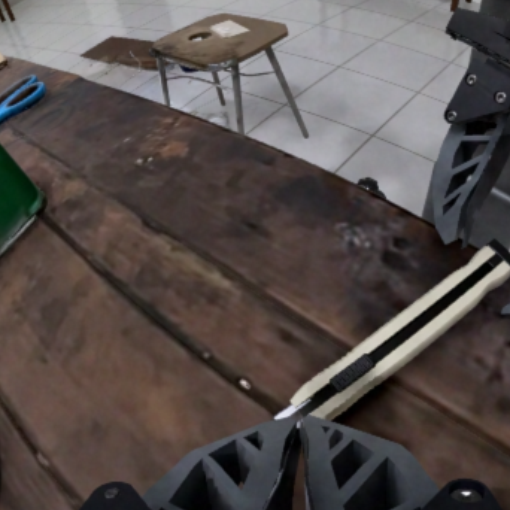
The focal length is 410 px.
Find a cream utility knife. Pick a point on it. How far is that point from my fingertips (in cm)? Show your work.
Where the fingertips would meet: at (300, 430), depth ≈ 11.9 cm
Cream utility knife: at (489, 276), depth ≈ 18.7 cm
Ahead = object depth − fingertip depth = 18.7 − 11.9 = 6.8 cm
Right of the fingertips ≈ 9.1 cm
Down from the fingertips ≈ -5.1 cm
Straight-line distance = √(ahead² + right² + down²) = √(6.8² + 9.1² + (-5.1)²) = 12.5 cm
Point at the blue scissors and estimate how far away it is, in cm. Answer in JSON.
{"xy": [3, 105], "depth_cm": 31.8}
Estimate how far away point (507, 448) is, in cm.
15.7
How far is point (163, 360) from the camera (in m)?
0.185
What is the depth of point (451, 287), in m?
0.185
